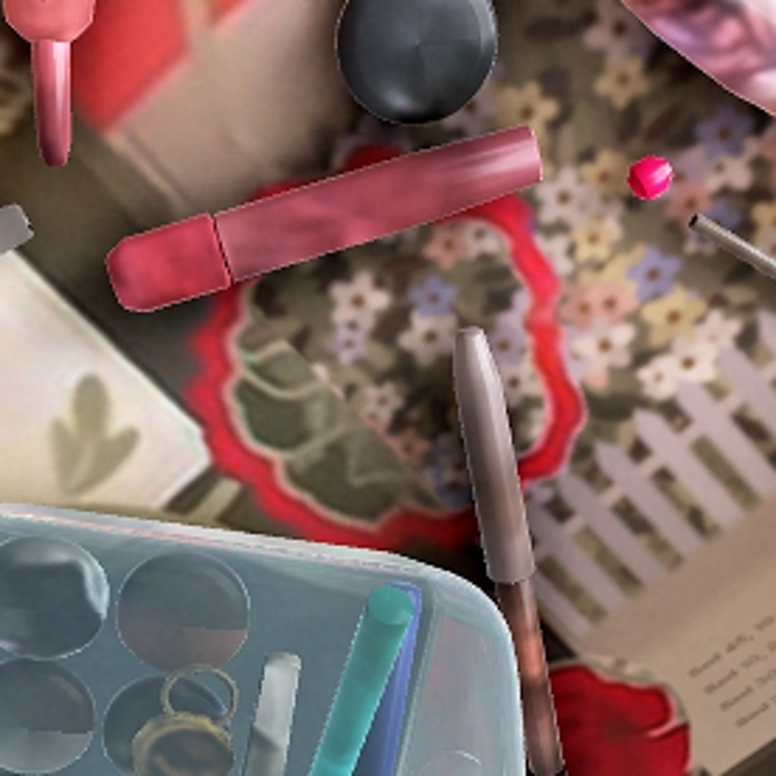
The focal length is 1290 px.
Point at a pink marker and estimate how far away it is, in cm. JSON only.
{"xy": [380, 201], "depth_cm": 21.9}
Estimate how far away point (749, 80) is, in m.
0.21
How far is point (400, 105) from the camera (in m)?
0.21
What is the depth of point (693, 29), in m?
0.21
